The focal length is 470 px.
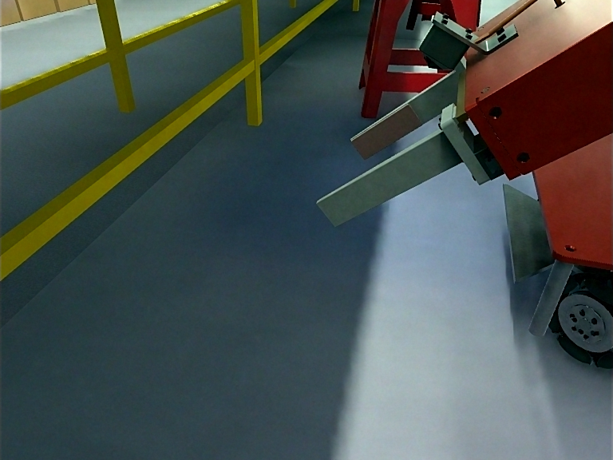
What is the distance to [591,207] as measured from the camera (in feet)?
2.02

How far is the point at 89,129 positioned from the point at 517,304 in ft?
4.33

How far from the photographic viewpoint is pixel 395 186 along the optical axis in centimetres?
27.0

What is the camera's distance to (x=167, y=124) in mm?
964

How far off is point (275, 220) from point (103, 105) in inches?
38.51

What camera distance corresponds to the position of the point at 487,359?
2.404 feet

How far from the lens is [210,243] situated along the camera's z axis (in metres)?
0.98

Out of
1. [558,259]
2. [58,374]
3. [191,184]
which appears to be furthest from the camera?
[191,184]

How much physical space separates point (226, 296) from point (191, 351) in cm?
13.4

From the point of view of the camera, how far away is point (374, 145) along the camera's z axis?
14.58 inches

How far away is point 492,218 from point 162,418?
0.81 meters

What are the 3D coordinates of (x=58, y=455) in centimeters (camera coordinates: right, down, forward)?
(-31.6, 28.7, 59.6)

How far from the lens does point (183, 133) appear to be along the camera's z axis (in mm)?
1459

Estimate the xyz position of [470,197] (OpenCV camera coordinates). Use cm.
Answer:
(40.4, -8.0, 115.2)

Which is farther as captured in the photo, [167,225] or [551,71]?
[167,225]

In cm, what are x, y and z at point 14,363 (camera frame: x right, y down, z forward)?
(-44.6, 20.4, 71.5)

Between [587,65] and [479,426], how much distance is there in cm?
57.2

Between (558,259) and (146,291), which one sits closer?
(558,259)

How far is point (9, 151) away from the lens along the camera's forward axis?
1.34 meters

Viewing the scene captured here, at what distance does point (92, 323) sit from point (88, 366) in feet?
0.31

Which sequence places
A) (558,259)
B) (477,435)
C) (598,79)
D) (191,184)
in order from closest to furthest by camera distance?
1. (598,79)
2. (558,259)
3. (477,435)
4. (191,184)

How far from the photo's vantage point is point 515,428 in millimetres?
635

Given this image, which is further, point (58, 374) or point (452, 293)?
point (452, 293)
